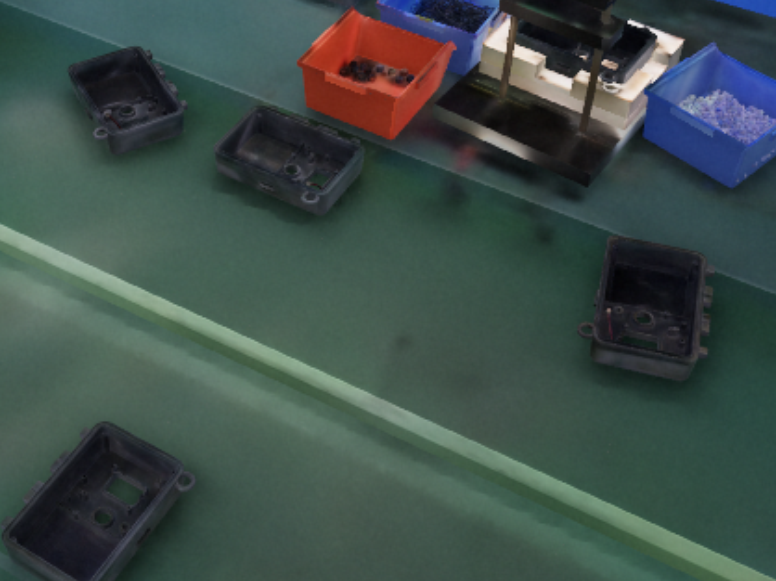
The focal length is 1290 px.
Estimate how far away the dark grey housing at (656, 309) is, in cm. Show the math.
Actual span ≈ 10.2 cm
Edges: (594, 296), (710, 321)
Span in the image = sqrt((710 - 594)^2 + (321 - 296)^2) = 119 px
Distance = focal length * actual span / span in the image = 1290 * 10.2 / 119 = 110.6 cm
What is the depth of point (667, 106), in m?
1.332
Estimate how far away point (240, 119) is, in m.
1.391
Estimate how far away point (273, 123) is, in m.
1.406
